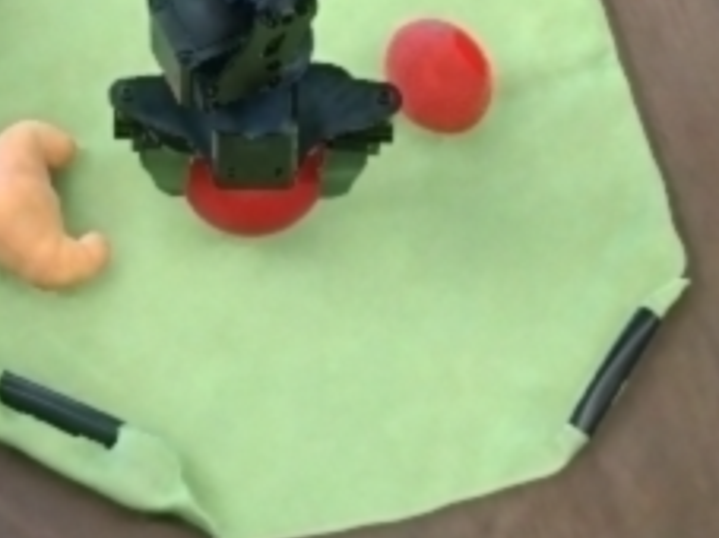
the point at x=248, y=409 z-depth: 2.46 m
range to the toy croissant at x=26, y=245: 2.46 m
the toy croissant at x=26, y=245 to the point at x=182, y=99 straight line: 0.13 m
depth to the point at x=502, y=242: 2.48 m
the point at x=55, y=286 distance to camera: 2.47 m
point-to-point distance the point at x=597, y=292–the point at x=55, y=286: 0.19 m
the point at x=182, y=99 depth estimate: 2.36 m
